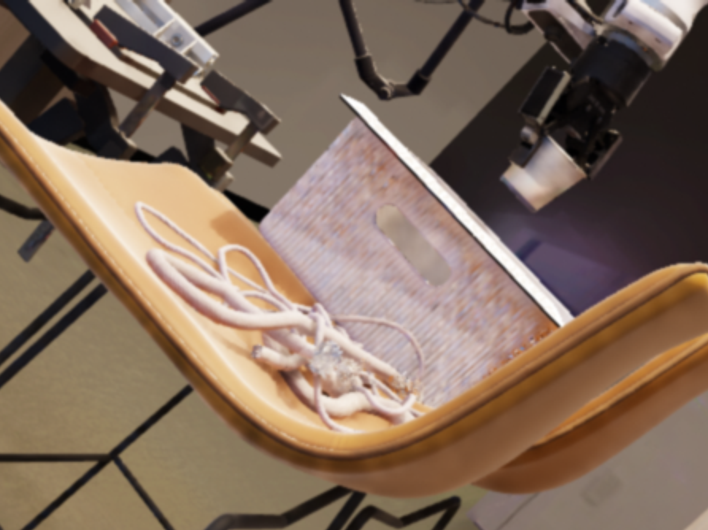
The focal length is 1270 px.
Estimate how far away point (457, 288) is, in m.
1.23
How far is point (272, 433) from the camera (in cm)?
81.4
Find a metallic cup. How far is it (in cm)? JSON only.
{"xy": [537, 189], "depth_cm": 137.4}
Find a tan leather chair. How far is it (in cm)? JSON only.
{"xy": [548, 372], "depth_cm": 78.3}
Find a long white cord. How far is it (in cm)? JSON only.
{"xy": [273, 292], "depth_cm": 116.2}
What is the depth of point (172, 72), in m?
1.25
